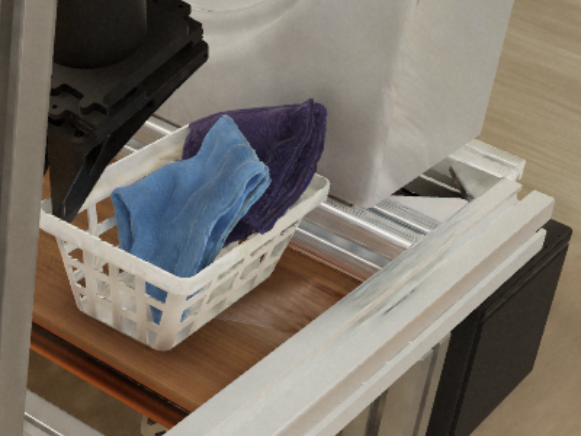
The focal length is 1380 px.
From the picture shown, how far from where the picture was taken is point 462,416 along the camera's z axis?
35.02 inches

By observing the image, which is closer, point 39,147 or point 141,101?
point 39,147

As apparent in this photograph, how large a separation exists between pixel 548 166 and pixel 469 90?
0.30 metres

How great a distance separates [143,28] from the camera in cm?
67.3

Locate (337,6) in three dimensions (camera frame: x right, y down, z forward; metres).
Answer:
(0.027, -0.120, 0.782)

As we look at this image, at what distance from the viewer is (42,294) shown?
767 millimetres

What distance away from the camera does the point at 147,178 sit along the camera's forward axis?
0.78m

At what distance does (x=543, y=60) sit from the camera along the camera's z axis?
1136 millimetres

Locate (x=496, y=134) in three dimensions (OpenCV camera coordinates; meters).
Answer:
(0.178, -0.072, 1.187)

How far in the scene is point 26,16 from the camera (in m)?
0.37

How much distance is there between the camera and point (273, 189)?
742mm

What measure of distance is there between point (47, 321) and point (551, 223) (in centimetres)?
36.9

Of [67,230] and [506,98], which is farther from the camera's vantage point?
[506,98]

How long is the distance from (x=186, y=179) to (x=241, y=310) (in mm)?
80

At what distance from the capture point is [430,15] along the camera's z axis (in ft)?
2.57

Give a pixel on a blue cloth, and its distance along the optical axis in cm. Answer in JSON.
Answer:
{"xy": [199, 207], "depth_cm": 73.3}

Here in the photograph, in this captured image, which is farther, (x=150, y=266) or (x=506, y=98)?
(x=506, y=98)

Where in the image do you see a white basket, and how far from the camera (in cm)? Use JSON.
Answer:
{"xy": [246, 271], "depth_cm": 81.5}

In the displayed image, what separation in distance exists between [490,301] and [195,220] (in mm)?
214
